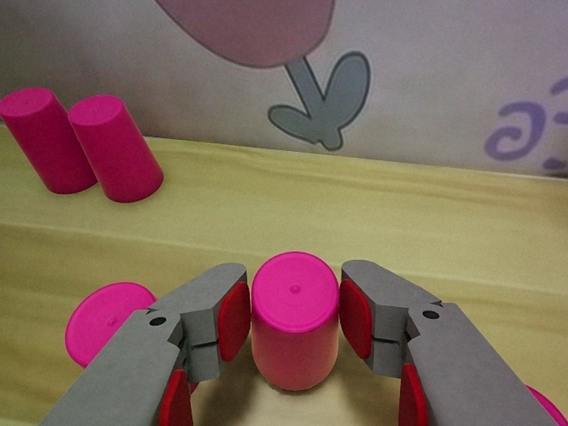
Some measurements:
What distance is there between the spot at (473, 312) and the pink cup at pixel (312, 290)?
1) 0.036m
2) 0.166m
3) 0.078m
2) 0.166m

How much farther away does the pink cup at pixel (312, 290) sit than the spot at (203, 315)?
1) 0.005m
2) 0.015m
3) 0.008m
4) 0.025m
4) 0.025m

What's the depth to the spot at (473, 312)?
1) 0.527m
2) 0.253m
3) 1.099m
2) 0.253m

